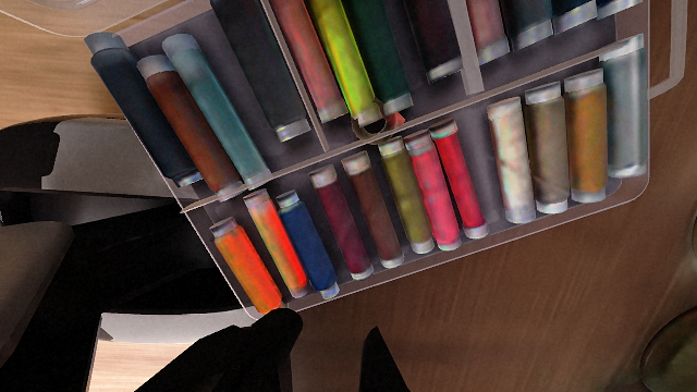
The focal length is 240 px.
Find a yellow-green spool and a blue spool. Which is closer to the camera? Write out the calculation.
Yellow-green spool: pixel (344, 72), depth ≈ 10.0 cm
Blue spool: pixel (310, 255), depth ≈ 12.1 cm
Compare the depths: 10.0 < 12.1
Closer to the camera: yellow-green spool
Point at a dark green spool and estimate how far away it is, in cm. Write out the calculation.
Location: (365, 21)
Edges: (361, 59), (397, 46)
Apparent size = √((397 - 361)² + (59 - 46)²) = 38 px
Real size ≈ 1.5 cm
Distance from the camera = focal length × real size / apparent size = 240 × 1.5 / 38 = 9.5 cm
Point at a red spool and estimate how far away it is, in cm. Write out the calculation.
Location: (465, 206)
Edges: (440, 120), (477, 238)
Apparent size = √((477 - 440)² + (238 - 120)²) = 124 px
Real size ≈ 6.4 cm
Distance from the camera = focal length × real size / apparent size = 240 × 6.4 / 124 = 12.4 cm
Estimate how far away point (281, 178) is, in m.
0.12
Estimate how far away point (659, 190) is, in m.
0.16
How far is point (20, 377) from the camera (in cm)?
37.8
